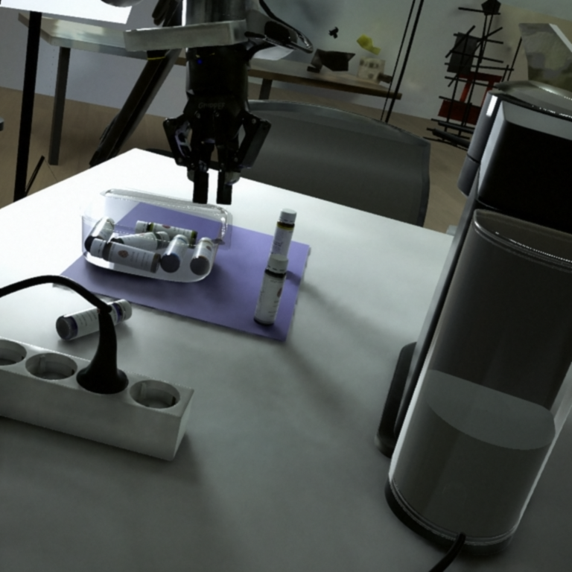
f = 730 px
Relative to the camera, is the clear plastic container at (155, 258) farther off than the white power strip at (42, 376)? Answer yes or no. Yes.
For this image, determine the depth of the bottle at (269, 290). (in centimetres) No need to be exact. 78
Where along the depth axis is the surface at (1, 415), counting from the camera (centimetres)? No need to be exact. 56
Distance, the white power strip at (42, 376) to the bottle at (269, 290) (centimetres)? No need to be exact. 28
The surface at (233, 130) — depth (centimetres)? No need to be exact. 84
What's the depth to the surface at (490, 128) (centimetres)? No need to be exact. 68
